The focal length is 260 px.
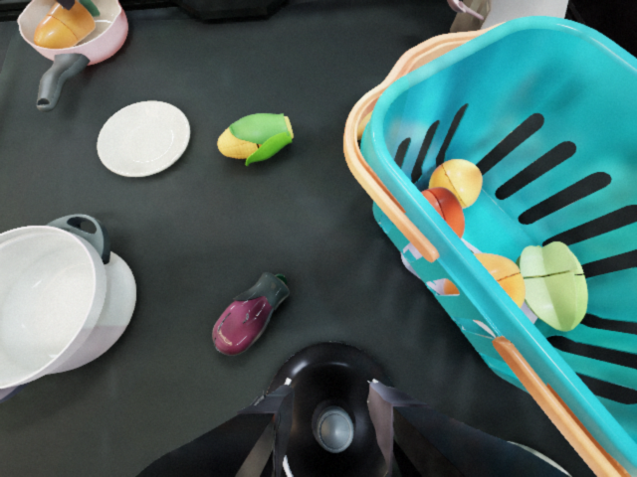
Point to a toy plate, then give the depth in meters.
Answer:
[123, 150], 0.289 meters

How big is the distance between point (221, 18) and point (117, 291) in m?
0.374

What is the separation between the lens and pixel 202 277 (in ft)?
0.821

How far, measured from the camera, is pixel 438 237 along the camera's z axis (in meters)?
0.128

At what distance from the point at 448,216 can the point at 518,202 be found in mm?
99

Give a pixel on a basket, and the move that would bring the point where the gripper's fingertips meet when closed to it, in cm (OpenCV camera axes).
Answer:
[480, 75], offset (11.2, -18.6, 8.4)

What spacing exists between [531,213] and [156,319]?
0.385m

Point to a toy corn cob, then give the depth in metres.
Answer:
(262, 133), 0.254 metres

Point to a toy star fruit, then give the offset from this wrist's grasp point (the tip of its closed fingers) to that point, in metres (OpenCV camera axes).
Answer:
[543, 285], offset (0.183, -0.028, 0.113)

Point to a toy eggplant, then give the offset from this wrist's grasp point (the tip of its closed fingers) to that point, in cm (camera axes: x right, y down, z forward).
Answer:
[233,340], offset (-7.1, 1.1, 9.7)

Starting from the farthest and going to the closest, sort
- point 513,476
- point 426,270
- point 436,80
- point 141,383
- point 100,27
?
1. point 100,27
2. point 141,383
3. point 426,270
4. point 436,80
5. point 513,476

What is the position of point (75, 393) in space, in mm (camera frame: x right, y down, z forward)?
(-205, 130, 220)

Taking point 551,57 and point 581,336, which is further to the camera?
point 581,336

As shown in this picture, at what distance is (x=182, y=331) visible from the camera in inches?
9.27

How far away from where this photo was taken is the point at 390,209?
0.141m

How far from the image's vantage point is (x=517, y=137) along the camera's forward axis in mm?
301

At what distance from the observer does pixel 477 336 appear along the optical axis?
0.613 ft

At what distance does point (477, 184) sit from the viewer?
0.761ft

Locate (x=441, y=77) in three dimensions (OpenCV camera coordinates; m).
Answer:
(0.078, -0.103, 0.166)

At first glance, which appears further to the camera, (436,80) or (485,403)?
(485,403)

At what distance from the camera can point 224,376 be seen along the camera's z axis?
0.225 meters

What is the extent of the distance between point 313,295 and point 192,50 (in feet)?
1.152
